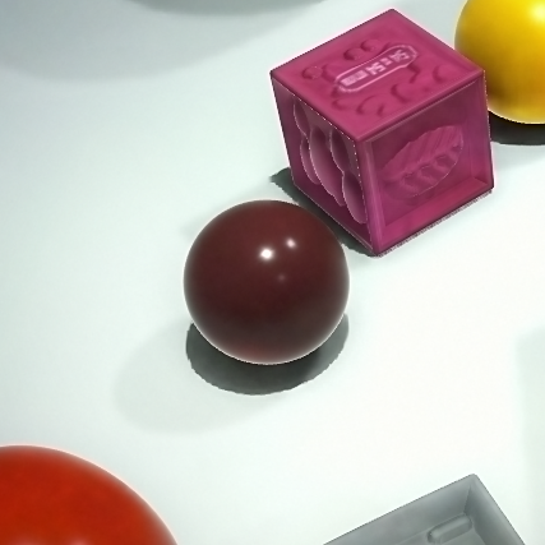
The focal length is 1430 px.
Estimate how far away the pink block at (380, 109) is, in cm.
50.6
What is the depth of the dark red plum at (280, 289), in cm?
45.1
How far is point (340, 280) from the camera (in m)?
0.447
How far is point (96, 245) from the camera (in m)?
0.519
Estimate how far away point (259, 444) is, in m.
0.442
